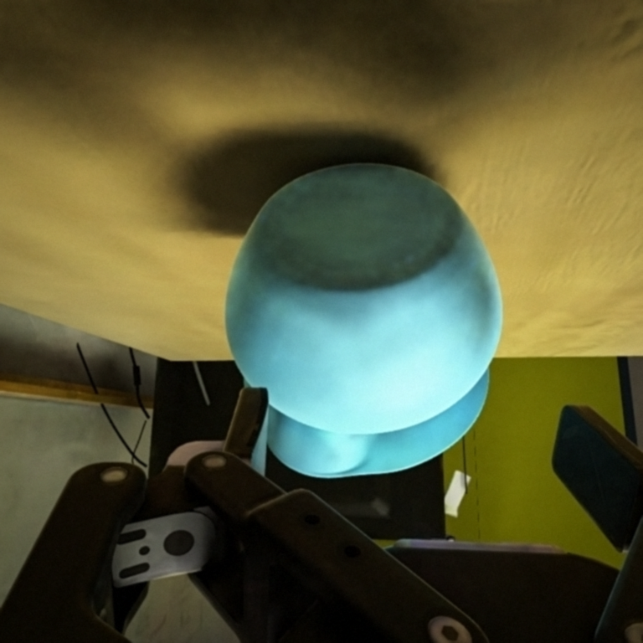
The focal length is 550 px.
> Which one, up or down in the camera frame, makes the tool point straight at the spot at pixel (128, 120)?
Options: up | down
up
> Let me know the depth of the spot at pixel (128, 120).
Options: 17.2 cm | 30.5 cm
17.2 cm
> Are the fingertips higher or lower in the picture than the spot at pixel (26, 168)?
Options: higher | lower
lower
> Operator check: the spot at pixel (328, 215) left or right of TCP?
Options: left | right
left
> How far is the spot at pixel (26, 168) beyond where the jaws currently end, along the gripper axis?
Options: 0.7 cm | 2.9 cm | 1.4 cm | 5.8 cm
5.8 cm
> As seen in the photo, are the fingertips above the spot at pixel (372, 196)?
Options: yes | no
no
